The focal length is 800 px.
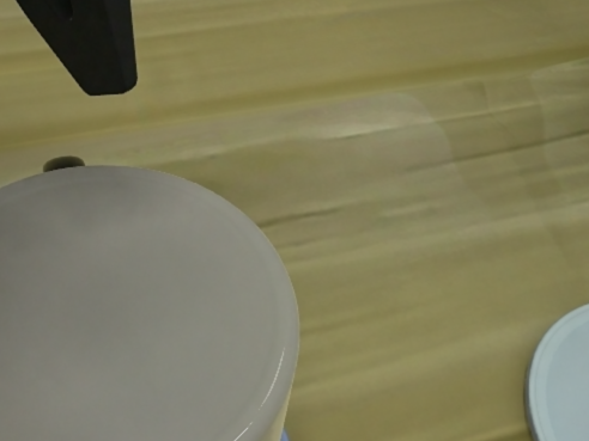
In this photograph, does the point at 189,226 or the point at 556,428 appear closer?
the point at 189,226

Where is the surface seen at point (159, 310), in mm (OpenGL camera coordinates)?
(-28, -18, -164)

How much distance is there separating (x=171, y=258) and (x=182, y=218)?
0.038 feet

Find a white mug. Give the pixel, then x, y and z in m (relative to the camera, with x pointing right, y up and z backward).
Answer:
[79, 273], at (-0.045, -0.011, -0.168)

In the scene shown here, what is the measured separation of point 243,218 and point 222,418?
48 mm

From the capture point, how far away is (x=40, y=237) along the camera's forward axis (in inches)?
6.78

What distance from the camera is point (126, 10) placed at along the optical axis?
0.130 m

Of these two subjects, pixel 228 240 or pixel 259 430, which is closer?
pixel 259 430

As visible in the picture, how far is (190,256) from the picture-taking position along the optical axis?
17.4cm

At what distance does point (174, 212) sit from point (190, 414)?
0.049m

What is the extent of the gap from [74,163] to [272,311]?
3.48 inches

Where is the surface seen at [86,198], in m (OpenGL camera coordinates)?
(-0.047, 0.005, -0.181)

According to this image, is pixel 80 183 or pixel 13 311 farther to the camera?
pixel 80 183

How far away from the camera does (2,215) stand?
0.574 feet

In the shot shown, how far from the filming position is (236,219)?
18.0 cm

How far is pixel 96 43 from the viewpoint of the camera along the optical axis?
0.440ft

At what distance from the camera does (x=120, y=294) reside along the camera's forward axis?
16.5 cm

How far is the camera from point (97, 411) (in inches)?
5.84
